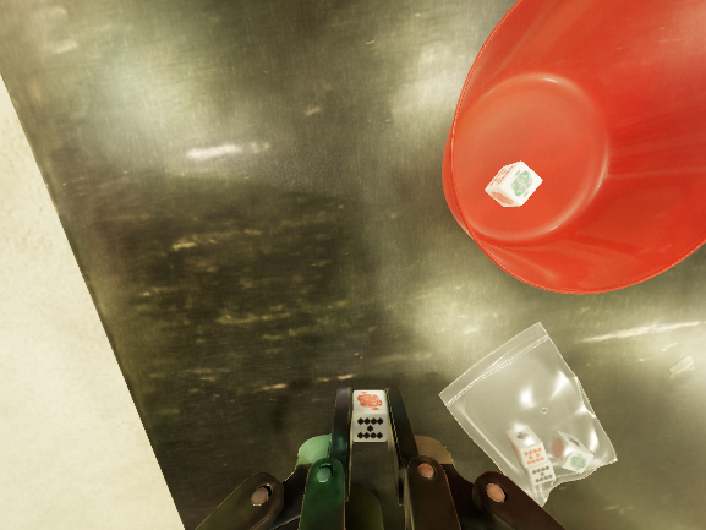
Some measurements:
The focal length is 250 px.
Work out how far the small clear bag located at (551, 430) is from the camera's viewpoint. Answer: 153 mm
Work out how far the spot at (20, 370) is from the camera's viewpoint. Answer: 605 mm
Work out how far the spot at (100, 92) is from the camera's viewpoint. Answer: 138 mm
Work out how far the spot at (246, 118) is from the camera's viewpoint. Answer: 139 mm
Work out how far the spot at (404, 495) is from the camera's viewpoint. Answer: 86 mm
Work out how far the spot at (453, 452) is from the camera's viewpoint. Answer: 177 mm
